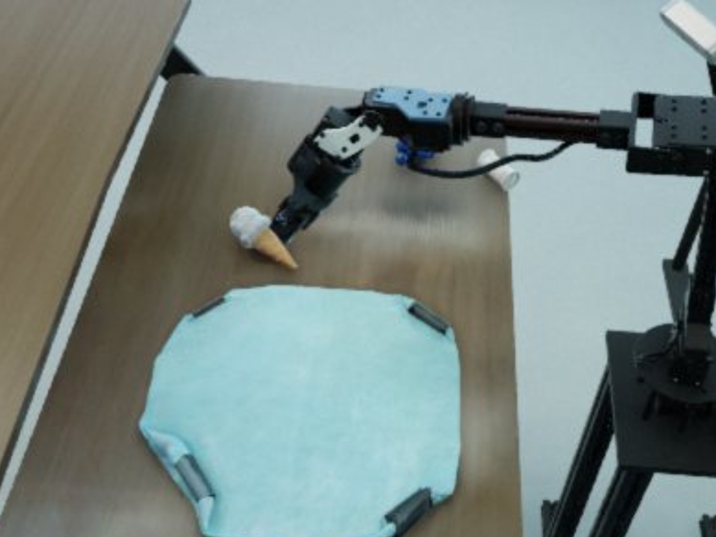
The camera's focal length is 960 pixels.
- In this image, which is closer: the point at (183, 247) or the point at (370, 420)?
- the point at (370, 420)
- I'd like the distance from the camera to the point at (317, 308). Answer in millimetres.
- approx. 1050 millimeters
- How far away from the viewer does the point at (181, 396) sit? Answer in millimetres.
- approx. 962 millimeters
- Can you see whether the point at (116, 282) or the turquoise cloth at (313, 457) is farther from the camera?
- the point at (116, 282)
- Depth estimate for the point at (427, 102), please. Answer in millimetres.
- approx. 822 millimeters
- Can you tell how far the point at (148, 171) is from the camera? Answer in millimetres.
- approx. 1203 millimeters
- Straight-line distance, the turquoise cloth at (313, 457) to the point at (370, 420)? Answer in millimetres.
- approx. 70 millimeters
